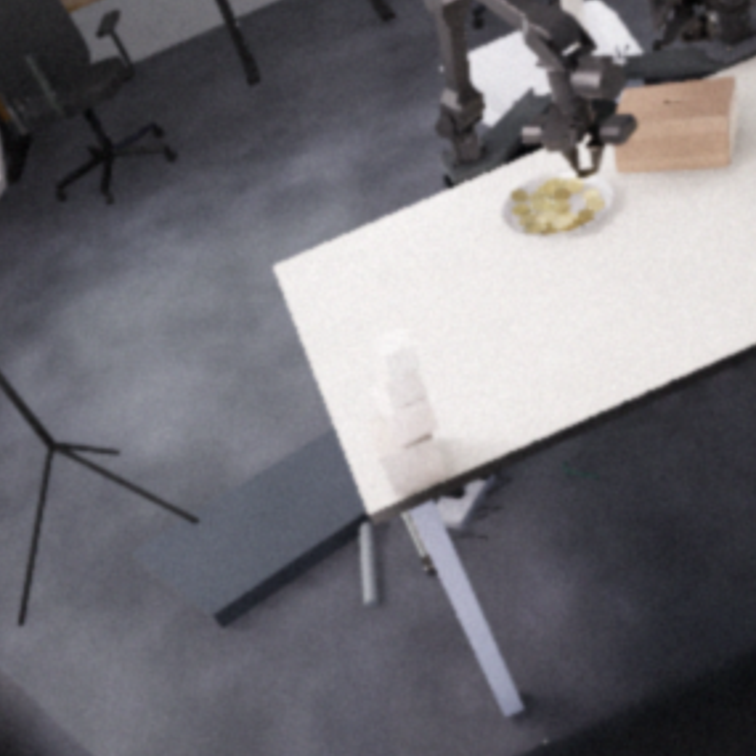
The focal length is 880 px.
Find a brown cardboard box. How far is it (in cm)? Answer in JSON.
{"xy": [683, 128], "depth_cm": 152.0}
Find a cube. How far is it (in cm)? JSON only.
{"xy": [412, 468], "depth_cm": 119.4}
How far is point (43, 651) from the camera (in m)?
2.194
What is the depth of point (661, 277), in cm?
138.0
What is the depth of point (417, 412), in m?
1.152
